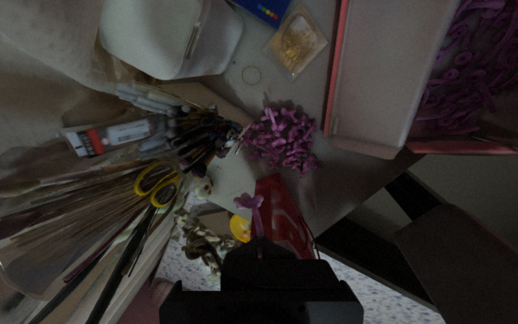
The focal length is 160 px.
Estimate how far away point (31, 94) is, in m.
0.17
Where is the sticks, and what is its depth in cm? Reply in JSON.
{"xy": [83, 235], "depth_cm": 18.4}
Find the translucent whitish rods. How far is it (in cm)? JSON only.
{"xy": [159, 98], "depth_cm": 22.5}
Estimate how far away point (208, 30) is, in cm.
20.6
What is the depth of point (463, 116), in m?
0.29
